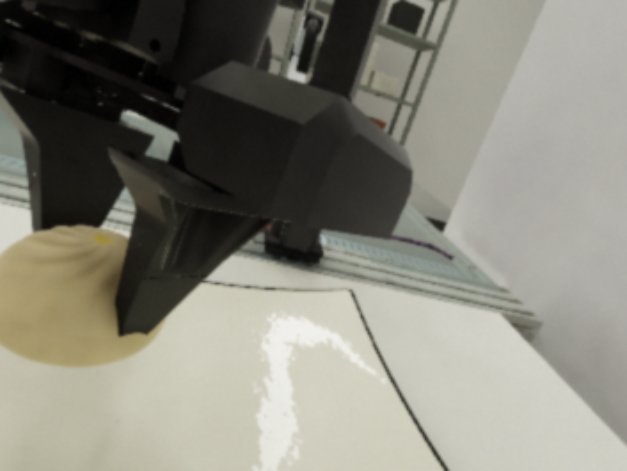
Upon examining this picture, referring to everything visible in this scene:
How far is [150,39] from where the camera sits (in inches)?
4.25

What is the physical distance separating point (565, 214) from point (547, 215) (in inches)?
1.11

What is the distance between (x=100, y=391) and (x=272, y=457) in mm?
89

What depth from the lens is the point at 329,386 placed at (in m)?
0.24

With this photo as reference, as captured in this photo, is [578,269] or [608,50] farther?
[608,50]

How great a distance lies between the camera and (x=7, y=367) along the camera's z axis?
0.19 m

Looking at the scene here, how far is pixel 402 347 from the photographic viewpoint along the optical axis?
0.32 metres

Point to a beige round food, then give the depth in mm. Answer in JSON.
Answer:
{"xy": [61, 304], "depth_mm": 130}

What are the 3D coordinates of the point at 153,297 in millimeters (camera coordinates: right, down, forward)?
(-54, 22, 138)

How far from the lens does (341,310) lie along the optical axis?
307 mm

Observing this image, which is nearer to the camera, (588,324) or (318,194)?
(318,194)

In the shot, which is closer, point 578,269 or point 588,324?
point 588,324

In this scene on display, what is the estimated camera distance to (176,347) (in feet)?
0.78

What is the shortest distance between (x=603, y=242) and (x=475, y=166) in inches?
12.44

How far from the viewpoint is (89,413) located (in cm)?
18.2

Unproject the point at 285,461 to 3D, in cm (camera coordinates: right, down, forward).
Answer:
(-1.3, 10.9, 18.5)

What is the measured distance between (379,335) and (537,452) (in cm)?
13.7

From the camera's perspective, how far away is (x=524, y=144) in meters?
0.58
